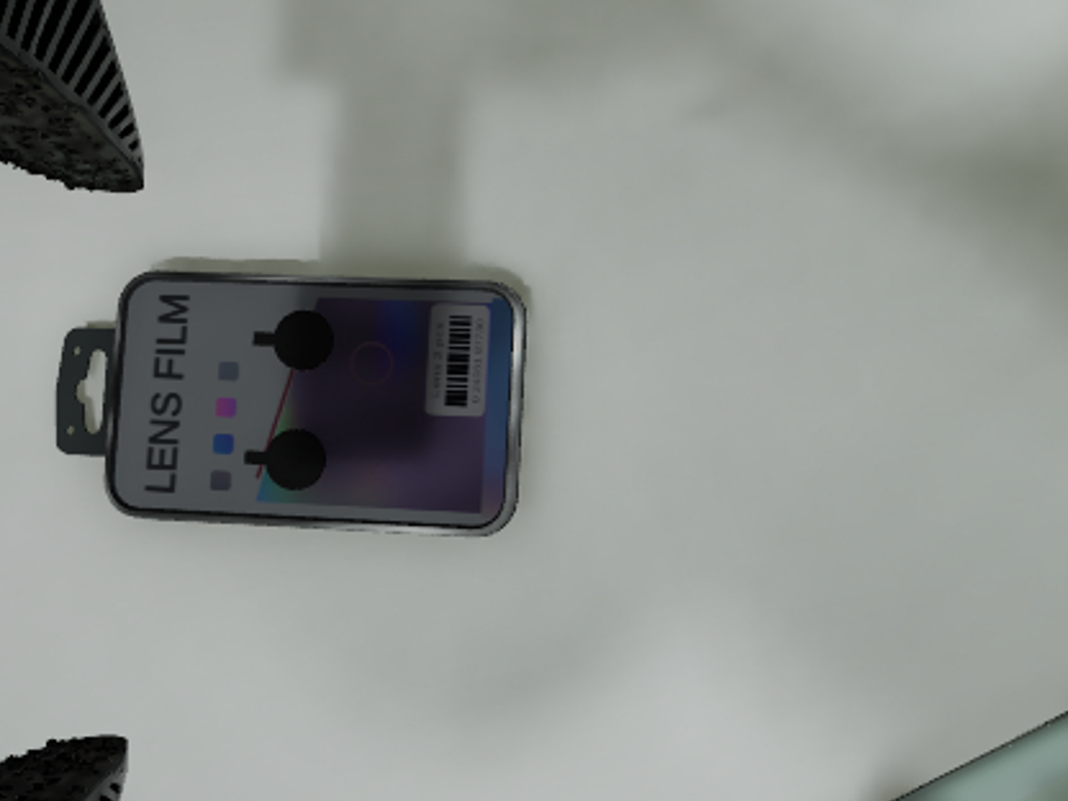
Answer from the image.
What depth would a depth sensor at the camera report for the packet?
0.278 metres
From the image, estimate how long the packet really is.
0.108 metres
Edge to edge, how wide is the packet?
0.055 metres
